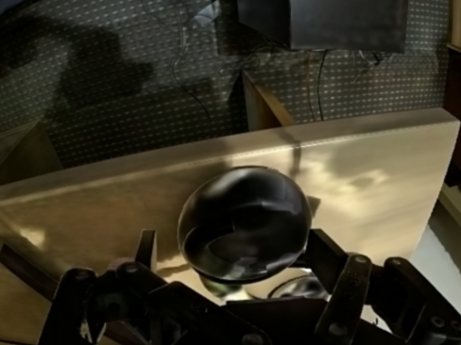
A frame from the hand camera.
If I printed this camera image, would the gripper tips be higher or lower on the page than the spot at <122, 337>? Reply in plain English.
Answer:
In the camera image, the gripper tips appear higher than the spot at <122, 337>.
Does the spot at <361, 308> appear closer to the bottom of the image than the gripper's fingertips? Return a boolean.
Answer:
True.
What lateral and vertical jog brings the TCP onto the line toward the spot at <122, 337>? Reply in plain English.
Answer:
In the wrist camera view, aligning the jaws with the spot at <122, 337> takes a move of 9.1 cm to the left and 14.2 cm down.
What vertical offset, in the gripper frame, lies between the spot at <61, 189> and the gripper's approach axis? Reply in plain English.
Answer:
Relative to where the jaws point in the wrist view, the spot at <61, 189> is 2.5 cm up.
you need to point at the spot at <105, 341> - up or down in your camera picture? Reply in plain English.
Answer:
To line up on the spot at <105, 341>, the camera view shows the gripper should go down.
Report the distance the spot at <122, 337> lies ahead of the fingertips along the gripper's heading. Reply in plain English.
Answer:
Along the tool axis, the spot at <122, 337> sits beyond the tool tip by 5.6 cm.
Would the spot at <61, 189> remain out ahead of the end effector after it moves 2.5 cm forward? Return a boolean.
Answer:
False
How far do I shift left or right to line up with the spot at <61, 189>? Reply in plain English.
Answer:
The left/right gap between the gripper fingers and the spot at <61, 189> measures 10.4 cm to the left.
